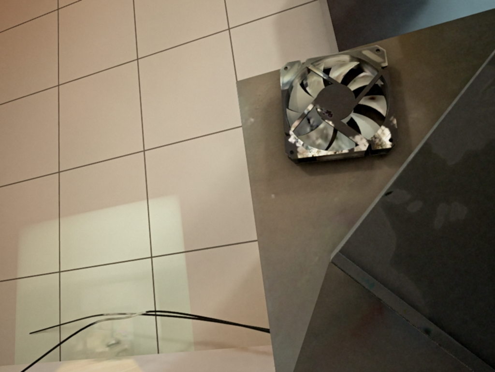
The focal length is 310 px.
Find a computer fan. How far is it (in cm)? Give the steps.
Location: (327, 105)
Edge pixels: (282, 113), (392, 98)
Apparent size = √((392 − 282)² + (113 − 98)²) = 111 px
Physical size ≈ 12.2 cm
Depth = focal length × physical size / apparent size = 310 × 12.2 / 111 = 34.1 cm
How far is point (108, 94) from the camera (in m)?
1.452
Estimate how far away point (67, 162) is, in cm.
144.4
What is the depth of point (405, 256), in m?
0.225
